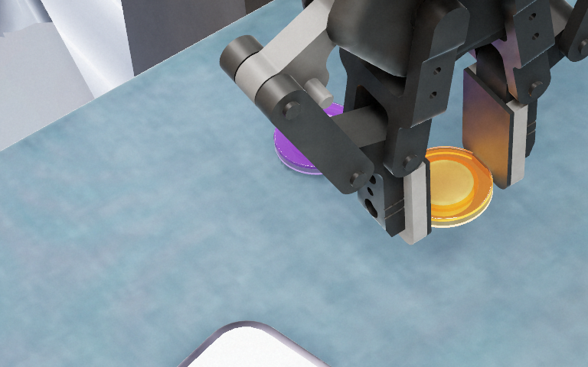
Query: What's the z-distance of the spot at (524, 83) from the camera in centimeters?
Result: 64.0 cm
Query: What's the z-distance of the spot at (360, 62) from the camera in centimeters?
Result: 61.9 cm
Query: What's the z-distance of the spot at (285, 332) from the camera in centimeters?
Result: 69.8 cm
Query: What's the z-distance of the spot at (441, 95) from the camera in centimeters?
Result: 60.8 cm
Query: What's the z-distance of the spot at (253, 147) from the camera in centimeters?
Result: 74.8 cm
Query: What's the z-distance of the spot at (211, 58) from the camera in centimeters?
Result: 77.6 cm
